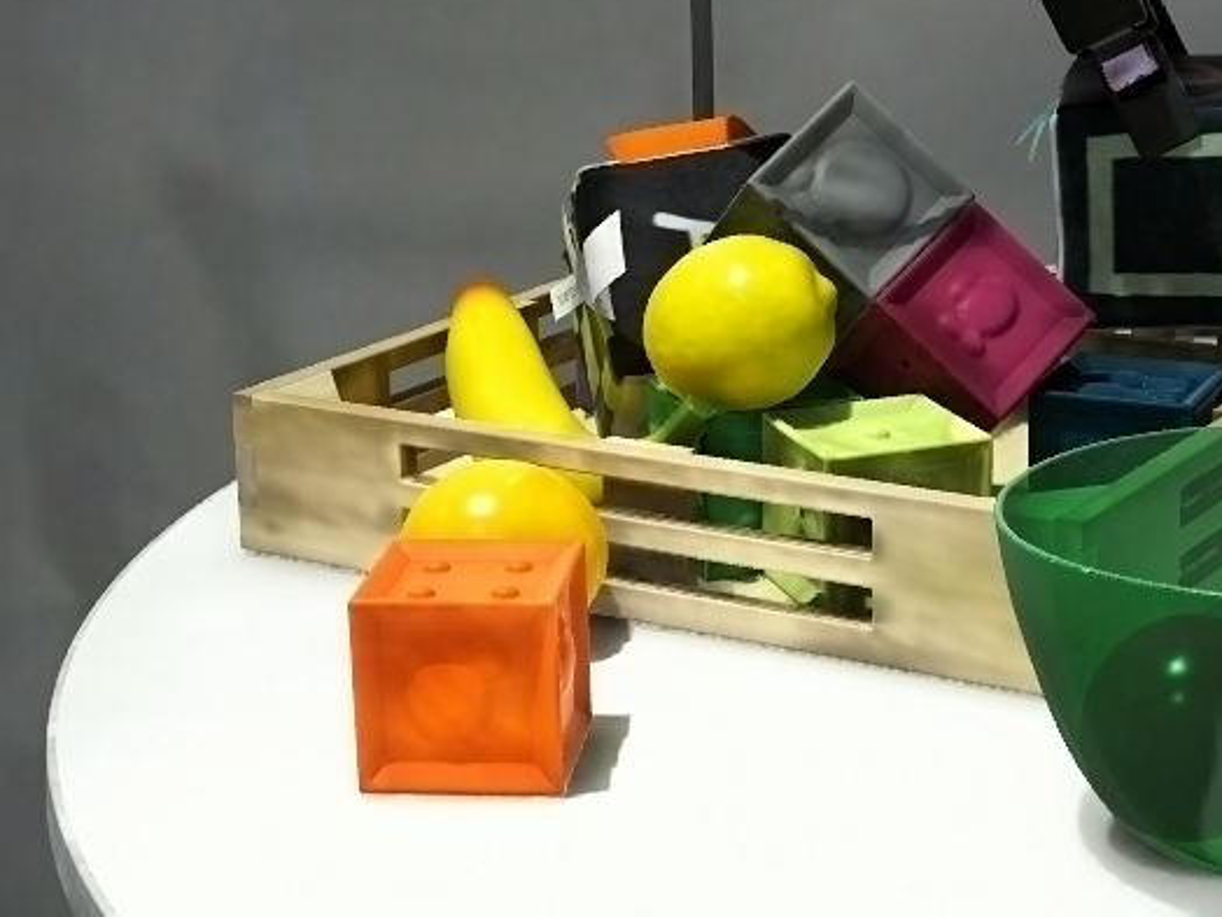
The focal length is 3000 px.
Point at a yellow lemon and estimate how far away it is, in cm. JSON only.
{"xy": [759, 306], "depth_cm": 89.5}
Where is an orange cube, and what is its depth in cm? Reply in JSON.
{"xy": [476, 647], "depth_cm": 76.7}
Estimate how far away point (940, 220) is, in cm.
93.6
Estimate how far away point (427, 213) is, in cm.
172.3
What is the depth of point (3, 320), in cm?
180.7
